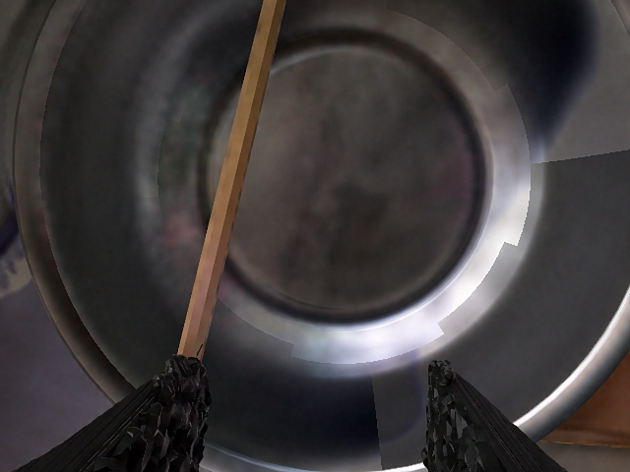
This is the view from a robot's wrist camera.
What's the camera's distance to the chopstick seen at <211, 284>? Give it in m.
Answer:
Looks like 0.157 m.
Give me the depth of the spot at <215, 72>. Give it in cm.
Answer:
I'd estimate 21.6 cm.
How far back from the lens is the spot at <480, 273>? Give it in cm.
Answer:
Approximately 21.1 cm.
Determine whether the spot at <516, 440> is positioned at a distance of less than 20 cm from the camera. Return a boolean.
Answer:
true
